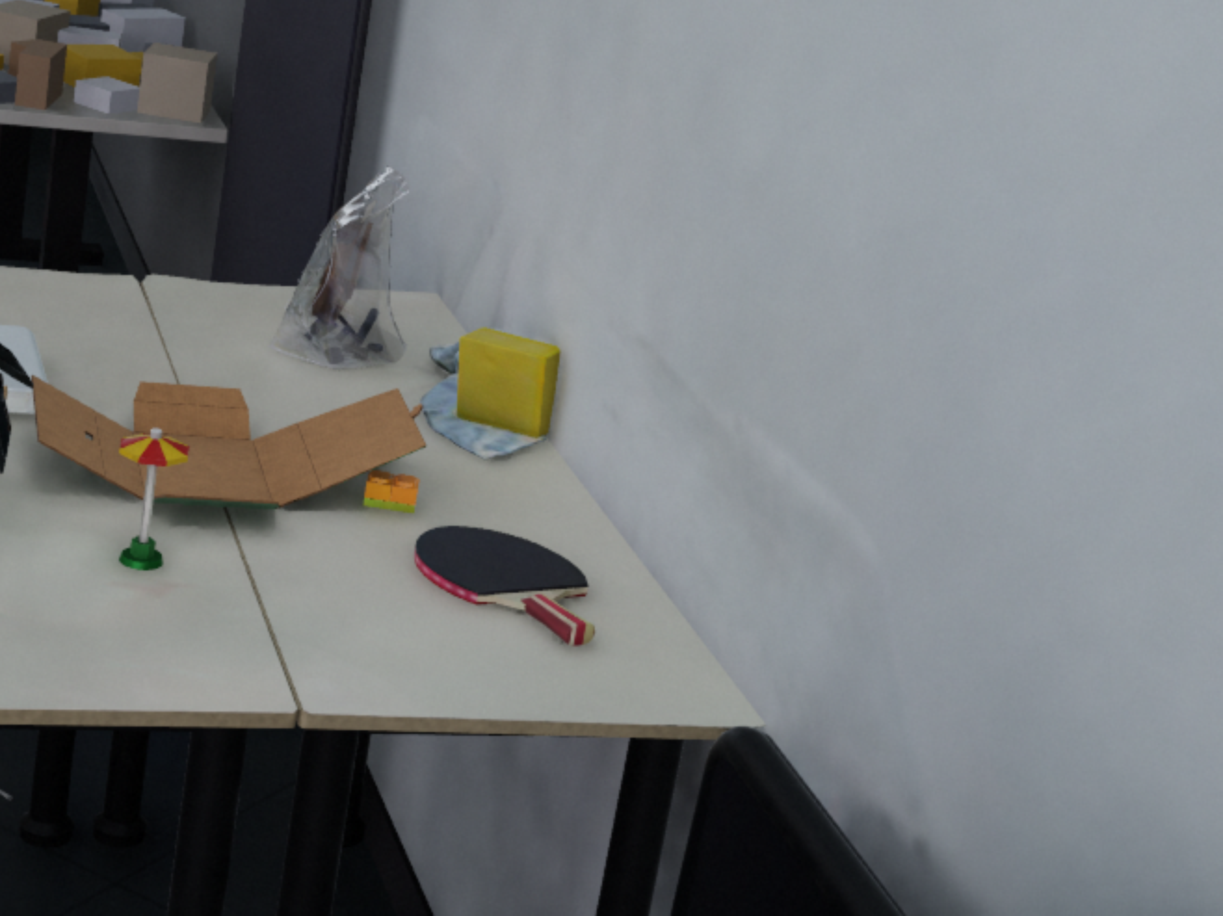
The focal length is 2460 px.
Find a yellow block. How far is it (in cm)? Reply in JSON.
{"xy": [525, 398], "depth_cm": 280.2}
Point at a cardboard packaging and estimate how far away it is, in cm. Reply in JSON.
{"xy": [186, 415], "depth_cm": 267.3}
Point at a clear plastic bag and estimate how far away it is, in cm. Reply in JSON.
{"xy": [342, 301], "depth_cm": 290.0}
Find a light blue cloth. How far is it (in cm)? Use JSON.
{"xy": [448, 355], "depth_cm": 296.1}
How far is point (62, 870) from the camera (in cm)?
327.1
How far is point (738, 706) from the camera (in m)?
2.233
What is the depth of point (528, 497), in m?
2.650
